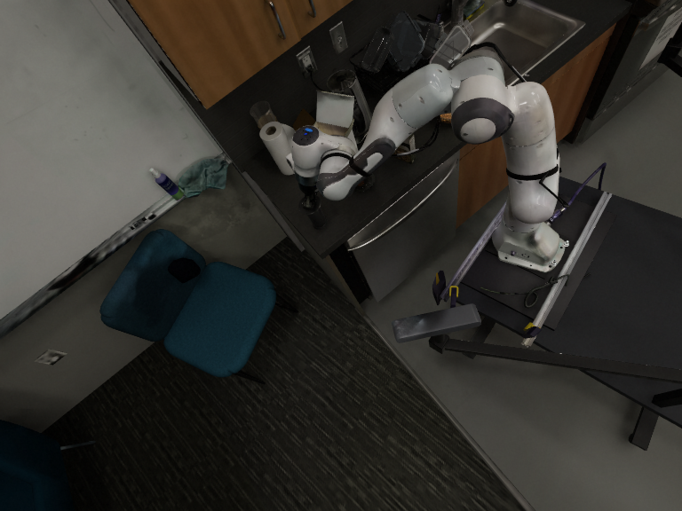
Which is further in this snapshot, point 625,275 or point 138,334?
point 138,334

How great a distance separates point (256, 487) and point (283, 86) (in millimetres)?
1877

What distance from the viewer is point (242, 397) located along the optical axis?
210.5 cm

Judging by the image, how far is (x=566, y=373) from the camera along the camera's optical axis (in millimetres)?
1788

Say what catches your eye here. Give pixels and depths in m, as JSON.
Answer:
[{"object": "blue chair", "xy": [205, 302], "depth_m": 1.897}, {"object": "clear bluish container", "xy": [408, 44], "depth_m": 1.552}, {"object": "dishwasher door", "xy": [376, 256], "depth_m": 1.653}, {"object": "whiteboard cleaner spray bottle", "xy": [173, 188], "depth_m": 1.654}, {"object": "green cloth", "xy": [208, 168], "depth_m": 1.688}]

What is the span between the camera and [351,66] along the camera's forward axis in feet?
5.482

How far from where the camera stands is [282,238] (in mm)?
2477

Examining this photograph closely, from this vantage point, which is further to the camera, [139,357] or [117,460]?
[139,357]

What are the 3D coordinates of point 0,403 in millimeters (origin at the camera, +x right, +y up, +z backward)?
(-1745, -758, -1954)

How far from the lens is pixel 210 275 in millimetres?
1962

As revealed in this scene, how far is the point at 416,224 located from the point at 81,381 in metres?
2.109

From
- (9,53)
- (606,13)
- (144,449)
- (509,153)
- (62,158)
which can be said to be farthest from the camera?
(144,449)

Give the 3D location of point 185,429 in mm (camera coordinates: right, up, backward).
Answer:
(-860, -963, -2105)

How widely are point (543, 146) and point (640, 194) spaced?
1690mm

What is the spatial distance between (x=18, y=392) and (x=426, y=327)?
2.278 m

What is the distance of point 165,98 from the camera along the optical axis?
143.1 centimetres

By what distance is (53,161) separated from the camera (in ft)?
4.404

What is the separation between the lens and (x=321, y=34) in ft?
4.851
